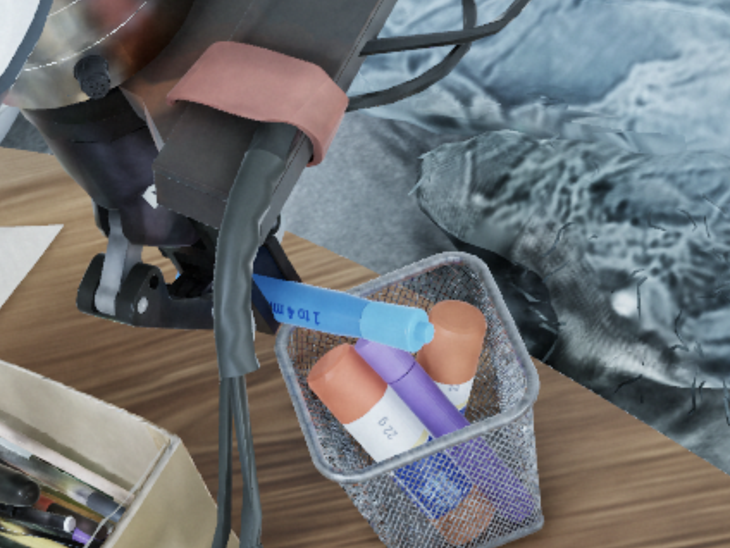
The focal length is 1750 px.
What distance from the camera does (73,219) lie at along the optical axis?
40.12 inches

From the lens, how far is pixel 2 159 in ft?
3.522

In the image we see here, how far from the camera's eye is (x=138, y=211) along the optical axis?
2.057ft

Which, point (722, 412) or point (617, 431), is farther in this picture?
point (722, 412)

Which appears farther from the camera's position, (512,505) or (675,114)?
(675,114)

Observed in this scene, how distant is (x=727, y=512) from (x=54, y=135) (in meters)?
0.352

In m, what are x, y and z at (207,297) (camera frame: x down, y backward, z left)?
(0.009, -0.674, 0.061)

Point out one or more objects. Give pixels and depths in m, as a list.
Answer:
- blue pen (283,304): 0.716 m
- purple marker (436,405): 0.766 m
- container (420,547): 0.802 m

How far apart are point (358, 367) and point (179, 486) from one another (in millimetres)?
93

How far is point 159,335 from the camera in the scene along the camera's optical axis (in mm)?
939

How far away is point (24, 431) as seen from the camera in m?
0.858

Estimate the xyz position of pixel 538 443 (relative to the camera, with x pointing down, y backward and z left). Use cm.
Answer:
(8.0, -82.5, -8.1)

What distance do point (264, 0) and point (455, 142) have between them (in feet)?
3.371

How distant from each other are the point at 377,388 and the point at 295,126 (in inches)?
9.80

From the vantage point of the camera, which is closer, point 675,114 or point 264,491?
point 264,491

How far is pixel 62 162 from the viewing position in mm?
621

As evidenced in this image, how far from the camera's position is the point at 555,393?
0.841 metres

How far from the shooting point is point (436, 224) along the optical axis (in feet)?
4.988
